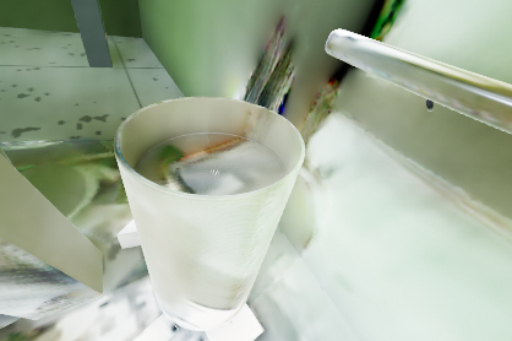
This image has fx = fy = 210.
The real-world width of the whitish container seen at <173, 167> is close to 7.2 cm.
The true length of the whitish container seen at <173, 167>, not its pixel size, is 13.0 cm.
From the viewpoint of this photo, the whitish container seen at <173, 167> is 11.3 cm away.
